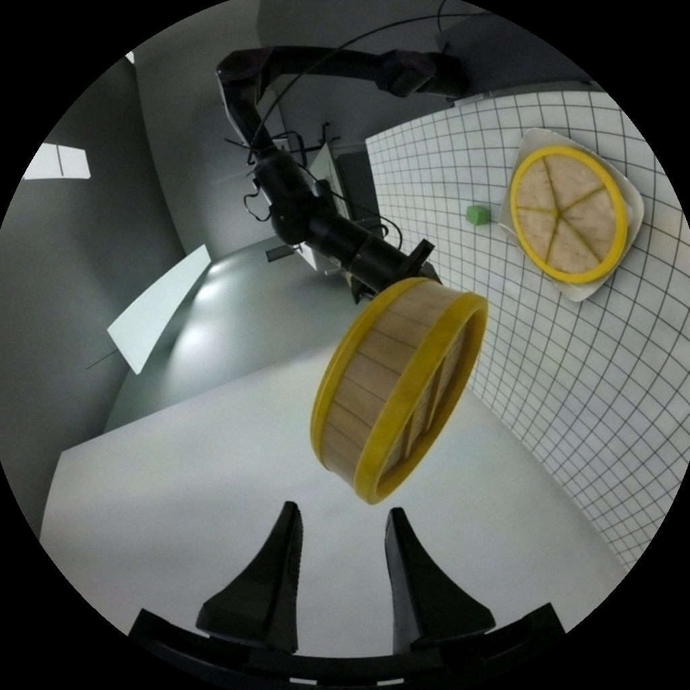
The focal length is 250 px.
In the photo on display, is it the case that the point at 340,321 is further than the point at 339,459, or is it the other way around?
the point at 340,321

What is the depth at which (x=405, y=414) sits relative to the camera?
0.13 m

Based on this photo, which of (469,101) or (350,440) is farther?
(469,101)

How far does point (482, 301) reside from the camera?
7.14 inches

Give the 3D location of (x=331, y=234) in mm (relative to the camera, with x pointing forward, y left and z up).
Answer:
(265, 15, 125)

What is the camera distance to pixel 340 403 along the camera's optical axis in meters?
0.16

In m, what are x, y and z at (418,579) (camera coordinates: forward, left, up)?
(0.055, -0.024, -0.078)

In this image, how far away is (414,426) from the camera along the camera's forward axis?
0.23m

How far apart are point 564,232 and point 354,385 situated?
38.4 centimetres

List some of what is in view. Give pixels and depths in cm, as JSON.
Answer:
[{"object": "bamboo steamer lid", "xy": [597, 233], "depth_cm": 19.4}, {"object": "bamboo steamer basket", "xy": [379, 394], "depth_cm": 14.6}]

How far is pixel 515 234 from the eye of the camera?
0.37 meters

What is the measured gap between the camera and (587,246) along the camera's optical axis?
21.5 centimetres

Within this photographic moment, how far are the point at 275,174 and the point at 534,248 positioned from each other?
0.42 metres

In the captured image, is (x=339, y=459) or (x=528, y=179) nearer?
(x=339, y=459)

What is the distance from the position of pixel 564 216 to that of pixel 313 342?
1551mm

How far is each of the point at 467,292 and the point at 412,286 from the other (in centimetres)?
4.6

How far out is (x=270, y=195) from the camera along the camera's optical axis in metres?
0.26

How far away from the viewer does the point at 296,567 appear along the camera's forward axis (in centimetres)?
7.5
